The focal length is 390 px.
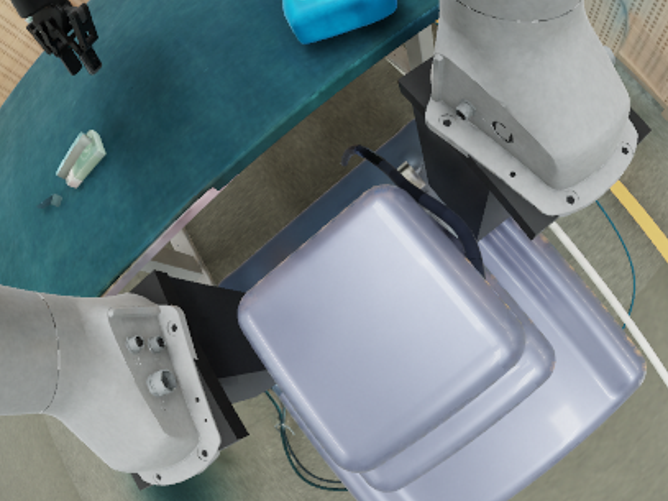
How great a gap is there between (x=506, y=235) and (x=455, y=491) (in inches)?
18.72

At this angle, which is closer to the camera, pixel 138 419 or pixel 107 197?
pixel 138 419

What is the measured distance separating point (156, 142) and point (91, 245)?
0.172 meters

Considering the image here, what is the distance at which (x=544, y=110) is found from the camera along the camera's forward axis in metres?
0.242

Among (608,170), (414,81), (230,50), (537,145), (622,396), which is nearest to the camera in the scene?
(537,145)

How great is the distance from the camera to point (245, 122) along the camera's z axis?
0.436 meters

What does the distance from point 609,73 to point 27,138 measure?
0.932 m

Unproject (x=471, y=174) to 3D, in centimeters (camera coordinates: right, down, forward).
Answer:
(15.4, -8.3, 41.5)

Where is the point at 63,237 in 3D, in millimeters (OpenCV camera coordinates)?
(-415, -13, 505)

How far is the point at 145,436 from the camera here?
0.301 m

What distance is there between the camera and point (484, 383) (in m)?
0.292

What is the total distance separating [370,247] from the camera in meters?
0.333

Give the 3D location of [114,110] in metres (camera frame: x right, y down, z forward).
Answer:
(-0.348, -0.211, 0.524)

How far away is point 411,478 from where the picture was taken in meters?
0.359

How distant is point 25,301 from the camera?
0.251 m

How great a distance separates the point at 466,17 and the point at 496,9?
2.8 centimetres

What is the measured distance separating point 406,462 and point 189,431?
0.709 feet

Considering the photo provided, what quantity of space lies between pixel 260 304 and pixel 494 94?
0.266 metres

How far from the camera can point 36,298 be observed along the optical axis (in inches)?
10.60

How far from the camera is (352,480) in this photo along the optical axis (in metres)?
0.638

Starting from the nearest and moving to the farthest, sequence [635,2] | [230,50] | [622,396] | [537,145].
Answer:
[537,145]
[230,50]
[622,396]
[635,2]

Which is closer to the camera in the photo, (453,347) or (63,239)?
(453,347)
